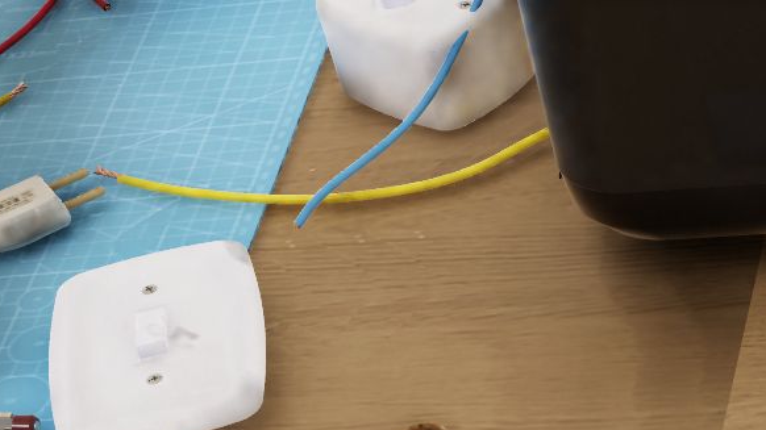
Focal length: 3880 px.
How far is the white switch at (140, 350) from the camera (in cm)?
149.9
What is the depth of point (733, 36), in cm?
141.4
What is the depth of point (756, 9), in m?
1.405
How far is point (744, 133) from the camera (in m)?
1.438
